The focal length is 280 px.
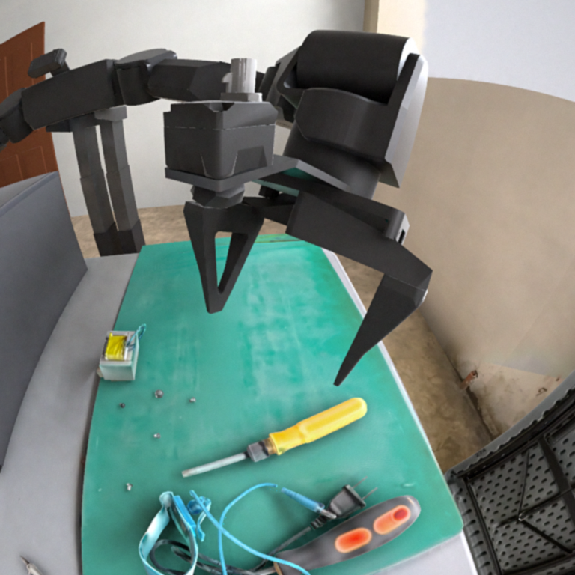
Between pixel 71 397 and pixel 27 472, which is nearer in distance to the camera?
pixel 27 472

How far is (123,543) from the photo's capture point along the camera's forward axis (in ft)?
0.403

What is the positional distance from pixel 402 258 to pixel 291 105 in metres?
0.262

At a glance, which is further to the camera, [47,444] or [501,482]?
[501,482]

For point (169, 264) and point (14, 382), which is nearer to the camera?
point (14, 382)

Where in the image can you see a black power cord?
(347, 505)

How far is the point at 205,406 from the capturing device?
0.233 meters

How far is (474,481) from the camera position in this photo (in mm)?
622

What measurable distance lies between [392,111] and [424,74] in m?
0.047

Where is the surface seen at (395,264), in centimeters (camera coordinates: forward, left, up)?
(11.2, -4.5, 1.0)

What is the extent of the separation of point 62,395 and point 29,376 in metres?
0.061

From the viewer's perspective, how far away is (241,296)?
0.355 m

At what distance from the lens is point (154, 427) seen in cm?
20.9

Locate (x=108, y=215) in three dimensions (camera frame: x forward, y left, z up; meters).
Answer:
(0.760, 0.570, 0.231)

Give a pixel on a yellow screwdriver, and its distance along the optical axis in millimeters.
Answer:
(344,415), 214 millimeters

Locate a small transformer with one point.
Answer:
[117,369]

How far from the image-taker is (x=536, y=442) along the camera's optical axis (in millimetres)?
476

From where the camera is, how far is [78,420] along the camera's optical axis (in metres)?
0.200

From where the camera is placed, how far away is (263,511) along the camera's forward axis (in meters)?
0.163

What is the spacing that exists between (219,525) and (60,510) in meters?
0.173
